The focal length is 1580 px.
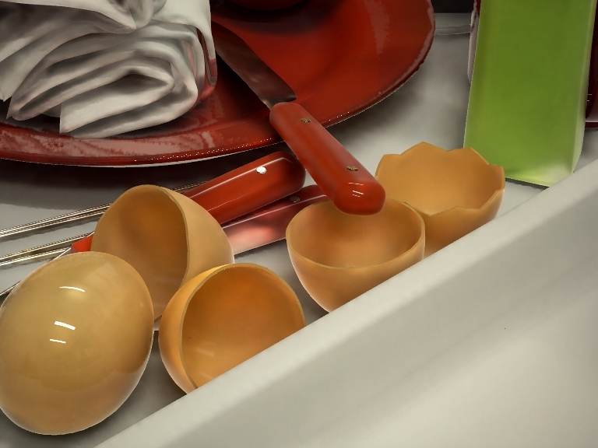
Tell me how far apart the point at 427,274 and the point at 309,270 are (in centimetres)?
3.7

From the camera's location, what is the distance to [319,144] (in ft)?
1.718

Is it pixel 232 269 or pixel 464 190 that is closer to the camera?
pixel 232 269

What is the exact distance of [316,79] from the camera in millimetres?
634

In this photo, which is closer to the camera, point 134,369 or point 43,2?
point 134,369

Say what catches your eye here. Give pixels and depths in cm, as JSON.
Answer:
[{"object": "red handled knife", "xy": [350, 194], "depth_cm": 48.9}, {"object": "brown egg", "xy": [59, 376], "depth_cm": 44.0}]

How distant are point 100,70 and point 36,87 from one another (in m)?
0.025

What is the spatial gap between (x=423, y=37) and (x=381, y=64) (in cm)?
2.6

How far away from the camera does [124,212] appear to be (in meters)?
0.512

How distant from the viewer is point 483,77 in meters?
0.575

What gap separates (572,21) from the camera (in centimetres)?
55.1

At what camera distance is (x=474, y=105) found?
583 mm

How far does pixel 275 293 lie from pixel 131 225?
0.065 metres

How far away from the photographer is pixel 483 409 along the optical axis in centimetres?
47.2

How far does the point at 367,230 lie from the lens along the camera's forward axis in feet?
1.726

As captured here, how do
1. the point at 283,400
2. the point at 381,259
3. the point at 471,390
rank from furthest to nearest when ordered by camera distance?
the point at 381,259 → the point at 471,390 → the point at 283,400

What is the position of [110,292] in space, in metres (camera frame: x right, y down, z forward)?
(-0.054, 0.020, 0.456)

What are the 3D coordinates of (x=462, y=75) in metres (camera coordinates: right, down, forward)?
(0.069, -0.063, 0.664)
